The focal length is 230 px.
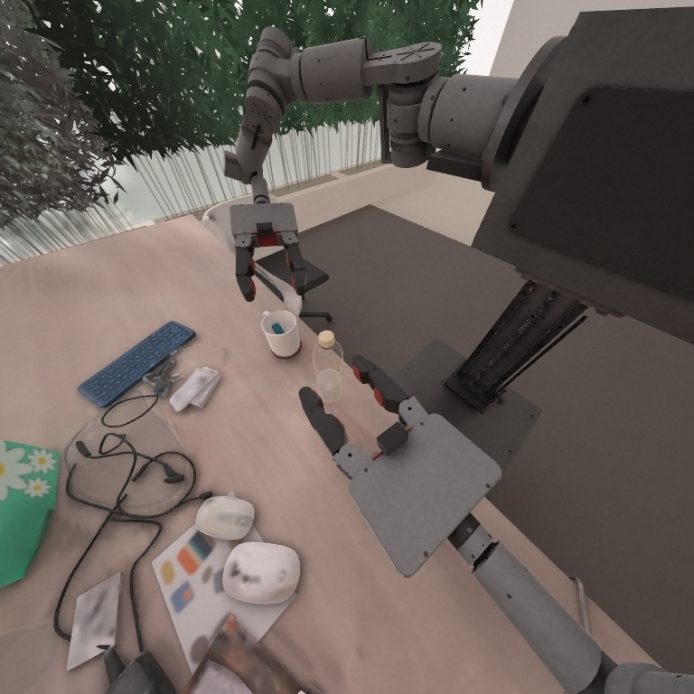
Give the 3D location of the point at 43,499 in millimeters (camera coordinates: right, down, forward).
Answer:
(-560, 281, 425)

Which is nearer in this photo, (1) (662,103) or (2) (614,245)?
(1) (662,103)

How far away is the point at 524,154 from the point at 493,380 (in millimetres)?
768

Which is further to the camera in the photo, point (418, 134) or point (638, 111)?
point (418, 134)

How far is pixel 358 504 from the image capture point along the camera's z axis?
29.0 cm

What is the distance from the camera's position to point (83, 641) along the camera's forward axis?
1.098 ft

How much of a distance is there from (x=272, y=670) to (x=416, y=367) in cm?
91.6

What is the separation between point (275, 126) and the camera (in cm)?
51.9

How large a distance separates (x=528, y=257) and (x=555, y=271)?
42 millimetres

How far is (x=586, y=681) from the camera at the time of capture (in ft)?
0.60

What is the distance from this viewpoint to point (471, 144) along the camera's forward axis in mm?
377

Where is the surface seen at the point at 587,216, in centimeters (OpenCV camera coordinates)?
(30.1, -16.3, 28.8)

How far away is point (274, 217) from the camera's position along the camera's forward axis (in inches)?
25.68

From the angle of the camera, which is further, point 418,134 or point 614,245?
point 418,134

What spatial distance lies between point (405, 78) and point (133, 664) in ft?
3.16

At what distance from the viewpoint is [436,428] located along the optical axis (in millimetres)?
345

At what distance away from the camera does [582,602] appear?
1.214ft
